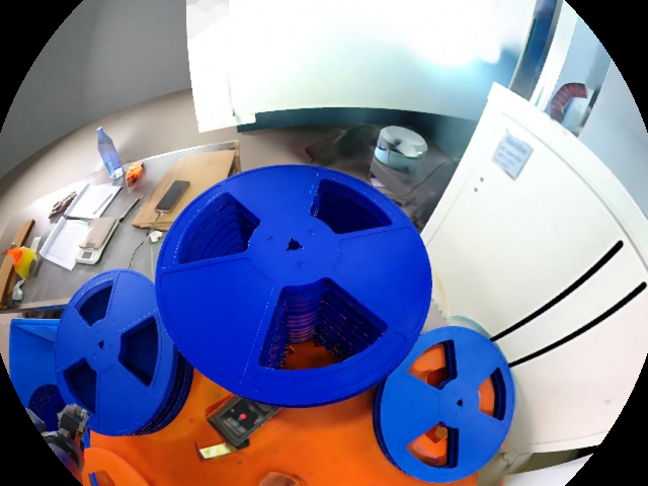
Is it the case that the blue spool at 117,408 lies farther from the camera than the white record book at 66,251?
nope
The black phone at 167,208 and the brown cardboard sheets at 212,164: how much farther off is the second one?
19.0 centimeters.
distance camera the surface at 359,223
Depth: 36.9 centimeters.
